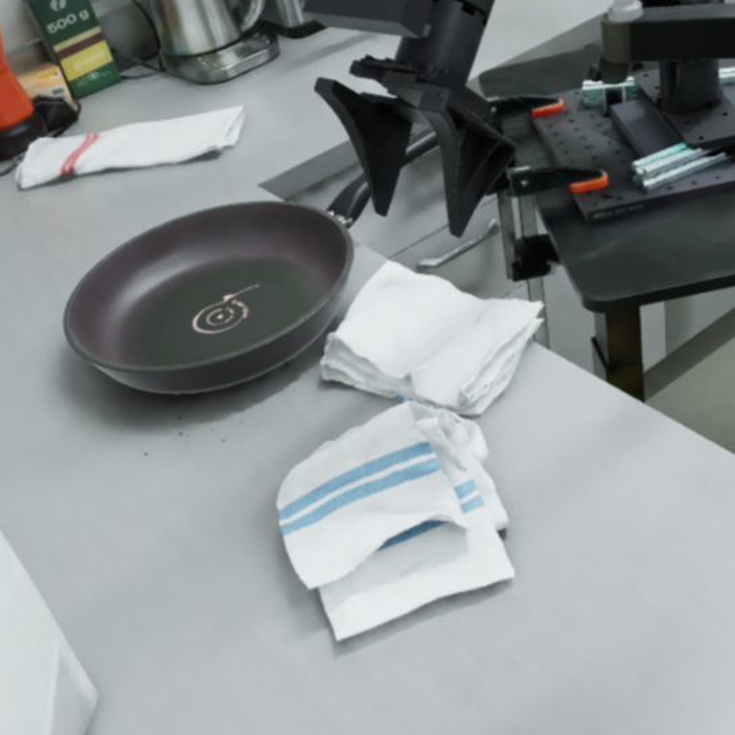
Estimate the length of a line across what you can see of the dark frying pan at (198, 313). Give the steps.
Physical span ≈ 30.6 cm
Edge pixels: (65, 335), (352, 263)
Span in the image = √((352 - 65)² + (335 - 263)²) = 296 px
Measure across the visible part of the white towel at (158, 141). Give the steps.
Physical span ≈ 33.8 cm
Edge pixels: (19, 165), (240, 128)
Span in the image = √((240 - 19)² + (165 - 128)²) = 224 px
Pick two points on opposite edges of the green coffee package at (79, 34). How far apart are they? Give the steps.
Physical span ≈ 10.1 cm
Edge pixels: (46, 49), (100, 26)
Span in the image = √((100 - 46)² + (49 - 26)²) = 59 px
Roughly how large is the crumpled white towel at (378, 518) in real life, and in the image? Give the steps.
Physical span ≈ 16.8 cm
Edge pixels: (287, 552), (491, 478)
Span in the image = √((491 - 287)² + (552 - 478)²) = 217 px
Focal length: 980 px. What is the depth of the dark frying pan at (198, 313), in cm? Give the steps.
Distance from the camera = focal length · physical span / span in the image = 980 · 30.6 / 296 = 101.3 cm
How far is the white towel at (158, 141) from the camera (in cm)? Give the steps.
Distance from the camera = focal length · physical span / span in the image = 980 · 33.8 / 224 = 147.9 cm
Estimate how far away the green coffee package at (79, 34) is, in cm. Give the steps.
Distance from the camera = focal length · physical span / span in the image = 980 · 10.1 / 59 = 167.8 cm
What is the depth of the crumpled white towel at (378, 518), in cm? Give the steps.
Distance from the camera = focal length · physical span / span in the image = 980 · 16.8 / 217 = 75.9 cm
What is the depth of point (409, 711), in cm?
64.5
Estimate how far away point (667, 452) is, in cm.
78.2
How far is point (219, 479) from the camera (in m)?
0.86
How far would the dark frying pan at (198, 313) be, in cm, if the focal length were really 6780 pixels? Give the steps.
Distance from the camera = focal length · physical span / span in the image = 6780 · 30.6 / 296 = 700.9 cm
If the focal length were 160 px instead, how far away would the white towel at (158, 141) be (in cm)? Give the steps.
Distance from the camera = focal length · physical span / span in the image = 160 · 33.8 / 224 = 24.1 cm
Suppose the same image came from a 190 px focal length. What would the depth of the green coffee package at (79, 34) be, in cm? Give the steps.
Distance from the camera = focal length · physical span / span in the image = 190 · 10.1 / 59 = 32.5 cm
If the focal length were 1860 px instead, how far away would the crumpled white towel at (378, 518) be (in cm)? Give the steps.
Distance from the camera = focal length · physical span / span in the image = 1860 · 16.8 / 217 = 144.0 cm
